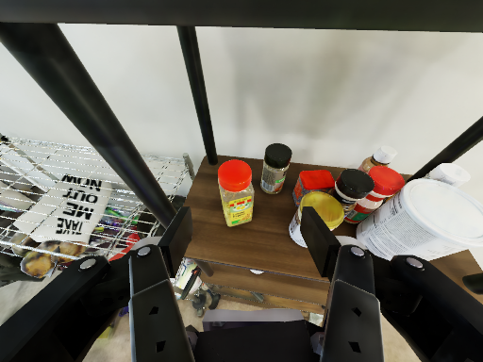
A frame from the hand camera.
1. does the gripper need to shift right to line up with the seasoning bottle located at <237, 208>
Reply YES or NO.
NO.
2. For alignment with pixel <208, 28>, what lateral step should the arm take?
Left by 78mm.
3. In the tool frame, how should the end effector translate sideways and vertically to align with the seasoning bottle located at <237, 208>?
Left by 12mm, then down by 95mm.
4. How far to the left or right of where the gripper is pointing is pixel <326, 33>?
Right by 173mm.
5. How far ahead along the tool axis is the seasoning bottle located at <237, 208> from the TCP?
163mm.
